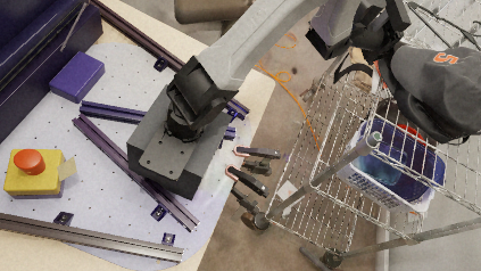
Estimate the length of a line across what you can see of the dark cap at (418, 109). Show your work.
Real span ~ 25.0 cm
Edges: (382, 77), (458, 145)
Span in pixels = sqrt((458 - 382)**2 + (145 - 77)**2) = 102 px
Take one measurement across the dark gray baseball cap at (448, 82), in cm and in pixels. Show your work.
Real span ~ 15.8 cm
Edges: (430, 106), (475, 49)
Span in pixels = sqrt((475 - 430)**2 + (106 - 49)**2) = 73 px
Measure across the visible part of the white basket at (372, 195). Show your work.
Real span ~ 26.7 cm
Edges: (338, 178), (428, 206)
Span in pixels = sqrt((428 - 338)**2 + (206 - 178)**2) = 94 px
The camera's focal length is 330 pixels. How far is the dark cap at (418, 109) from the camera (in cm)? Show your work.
Distance = focal length * real span / span in pixels = 330 * 25.0 / 102 = 80.9 cm
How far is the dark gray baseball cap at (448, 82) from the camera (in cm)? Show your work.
Distance = focal length * real span / span in pixels = 330 * 15.8 / 73 = 71.4 cm
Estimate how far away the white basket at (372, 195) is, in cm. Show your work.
Distance = focal length * real span / span in pixels = 330 * 26.7 / 94 = 93.7 cm
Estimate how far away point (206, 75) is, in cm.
49.6
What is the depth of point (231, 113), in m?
0.819
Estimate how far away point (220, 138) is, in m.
0.624
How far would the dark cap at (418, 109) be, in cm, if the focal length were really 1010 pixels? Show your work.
Distance = focal length * real span / span in pixels = 1010 * 25.0 / 102 = 247.5 cm
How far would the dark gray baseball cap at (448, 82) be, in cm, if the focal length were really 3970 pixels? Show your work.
Distance = focal length * real span / span in pixels = 3970 * 15.8 / 73 = 859.3 cm
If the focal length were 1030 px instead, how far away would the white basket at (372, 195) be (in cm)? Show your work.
Distance = focal length * real span / span in pixels = 1030 * 26.7 / 94 = 292.6 cm
